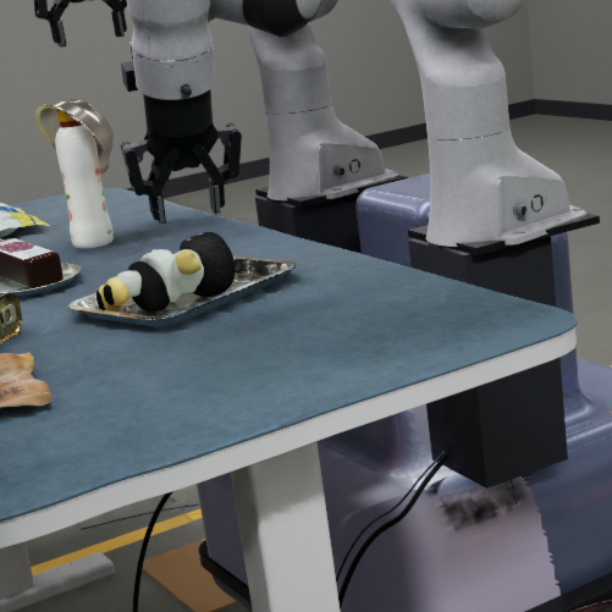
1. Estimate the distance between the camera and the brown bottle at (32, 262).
~1.84m.
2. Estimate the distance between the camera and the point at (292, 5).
~1.46m.
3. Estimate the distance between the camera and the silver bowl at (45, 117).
~2.09m.
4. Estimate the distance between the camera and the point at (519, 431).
~1.87m.
